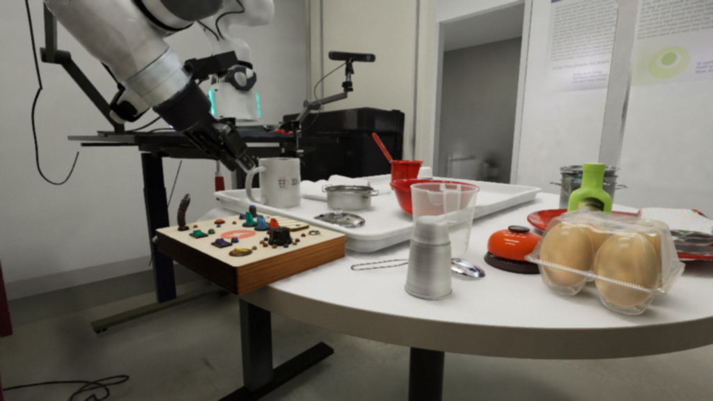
The camera depth at the wooden busy board at (x=262, y=245) is 37.4cm.
In this image, the depth of the silver pot at (x=347, y=202) is roughly 66.2cm.
Depth-wise, of the white mug at (x=287, y=195) and pixel (x=425, y=36), the nearer is the white mug at (x=287, y=195).
A string stretched from pixel (x=42, y=358) to the white mug at (x=287, y=195) would measure 147.7cm.
Depth-wise, pixel (x=42, y=358) exceeds the grey container at (x=433, y=239) by 108.3cm.
Looking through the camera, pixel (x=152, y=399) is about 118.0cm away.
Pixel (x=166, y=257) lies at roughly 170.6cm from the camera.
Taking depth into account, the grey container at (x=433, y=239) and the wooden busy board at (x=262, y=245) are 18.2cm apart.
